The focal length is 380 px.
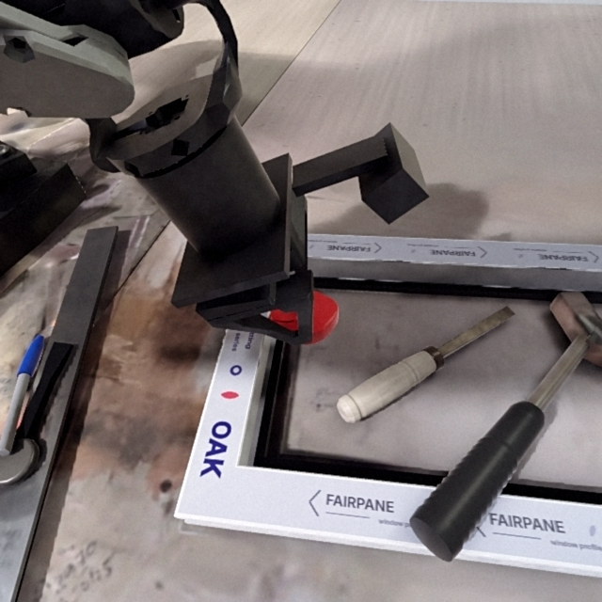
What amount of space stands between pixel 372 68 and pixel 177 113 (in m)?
0.628

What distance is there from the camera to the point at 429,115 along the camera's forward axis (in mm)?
578

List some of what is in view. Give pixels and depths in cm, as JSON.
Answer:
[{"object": "pen", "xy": [9, 435], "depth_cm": 27.8}, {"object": "dark bar", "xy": [19, 459], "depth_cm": 27.4}]

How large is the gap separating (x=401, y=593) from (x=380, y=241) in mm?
275

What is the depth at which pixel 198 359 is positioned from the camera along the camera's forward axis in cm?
34.0

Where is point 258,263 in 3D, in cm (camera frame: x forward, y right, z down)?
(19.1, -2.1, -1.9)

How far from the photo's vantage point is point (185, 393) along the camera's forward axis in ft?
1.053

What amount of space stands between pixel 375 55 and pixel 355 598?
2.686 ft

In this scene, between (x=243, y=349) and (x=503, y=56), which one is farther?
(x=503, y=56)

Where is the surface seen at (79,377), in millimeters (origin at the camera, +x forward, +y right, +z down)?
(336, -194, 67)

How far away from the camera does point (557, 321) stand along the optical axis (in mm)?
344

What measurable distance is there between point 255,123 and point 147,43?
0.489 metres

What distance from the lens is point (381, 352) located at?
335mm

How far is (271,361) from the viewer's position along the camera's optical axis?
0.329m

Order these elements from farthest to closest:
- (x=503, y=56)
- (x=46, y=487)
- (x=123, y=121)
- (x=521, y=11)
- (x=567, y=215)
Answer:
(x=521, y=11) → (x=503, y=56) → (x=567, y=215) → (x=46, y=487) → (x=123, y=121)

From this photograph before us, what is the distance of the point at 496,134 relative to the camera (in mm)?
536

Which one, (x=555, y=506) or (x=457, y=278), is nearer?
(x=555, y=506)

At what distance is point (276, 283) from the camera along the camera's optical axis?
0.721 ft
